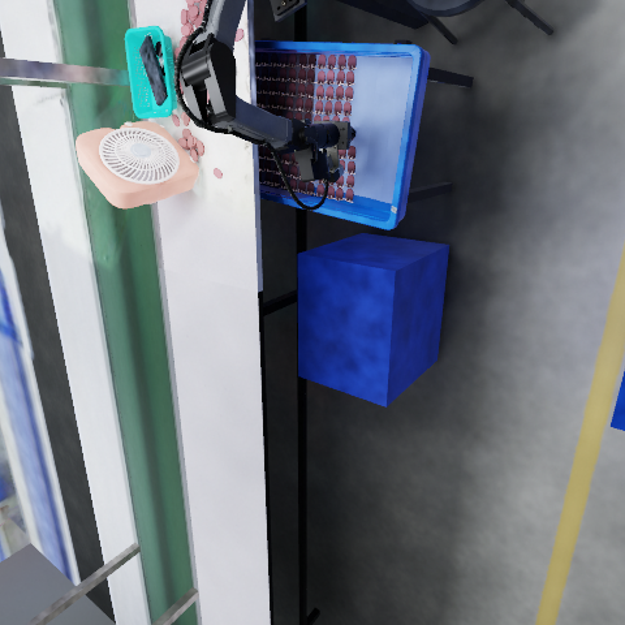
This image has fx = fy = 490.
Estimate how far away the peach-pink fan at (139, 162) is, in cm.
129.4
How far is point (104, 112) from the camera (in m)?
1.54
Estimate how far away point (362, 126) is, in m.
1.27
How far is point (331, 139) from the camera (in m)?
1.16
